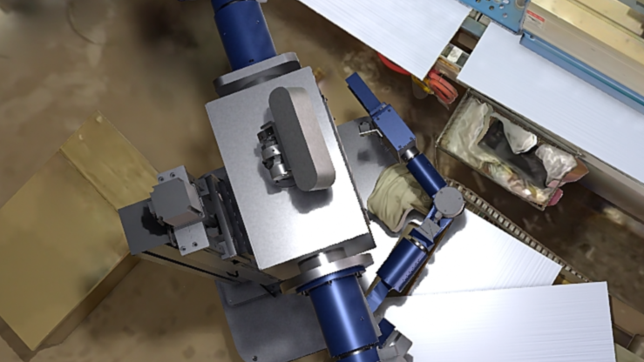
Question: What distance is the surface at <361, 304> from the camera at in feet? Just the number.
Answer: 5.3

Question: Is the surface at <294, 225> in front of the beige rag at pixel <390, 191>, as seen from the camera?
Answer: Yes.

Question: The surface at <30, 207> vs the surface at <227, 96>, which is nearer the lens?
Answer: surface at <227, 96>

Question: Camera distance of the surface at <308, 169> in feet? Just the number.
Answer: 4.7

